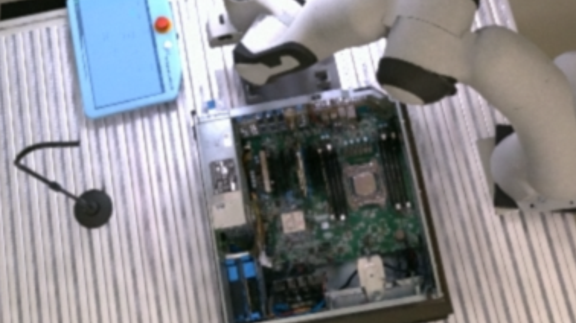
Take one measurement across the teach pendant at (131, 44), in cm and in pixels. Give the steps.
True size ~ 23.0 cm
Edge pixels: (76, 58), (177, 34)
Apparent size = sqrt((177 - 76)**2 + (58 - 34)**2) = 104 px
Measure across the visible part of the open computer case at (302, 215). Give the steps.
True size ~ 41.4 cm
Edge pixels: (210, 230), (427, 197)
Apparent size = sqrt((427 - 210)**2 + (230 - 197)**2) = 219 px
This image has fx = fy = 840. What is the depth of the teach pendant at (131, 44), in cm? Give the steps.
Distance = focal length * true size / apparent size = 840 * 23.0 / 104 = 185.8 cm
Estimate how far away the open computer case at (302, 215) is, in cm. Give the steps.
Distance = focal length * true size / apparent size = 840 * 41.4 / 219 = 158.8 cm
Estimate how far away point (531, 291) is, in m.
1.66
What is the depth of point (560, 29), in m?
2.53
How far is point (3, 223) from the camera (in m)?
1.78
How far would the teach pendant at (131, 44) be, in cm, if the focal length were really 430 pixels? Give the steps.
Distance = focal length * true size / apparent size = 430 * 23.0 / 104 = 95.1 cm
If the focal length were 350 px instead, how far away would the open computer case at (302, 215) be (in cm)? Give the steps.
Distance = focal length * true size / apparent size = 350 * 41.4 / 219 = 66.2 cm
